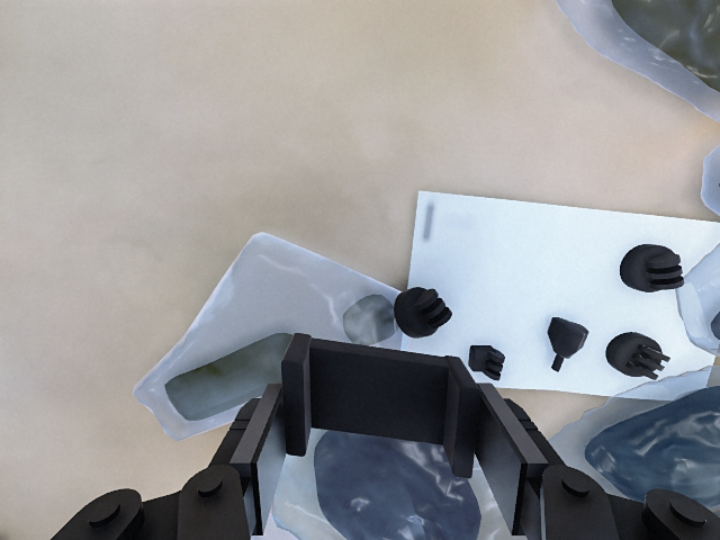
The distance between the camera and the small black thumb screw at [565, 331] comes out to seventeen centimetres.
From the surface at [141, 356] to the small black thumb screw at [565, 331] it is twenty-four centimetres.
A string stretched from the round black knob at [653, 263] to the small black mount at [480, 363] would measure ten centimetres.
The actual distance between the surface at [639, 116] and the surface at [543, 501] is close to twenty centimetres.
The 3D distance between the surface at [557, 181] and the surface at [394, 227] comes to nine centimetres.
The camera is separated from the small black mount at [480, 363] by nineteen centimetres.
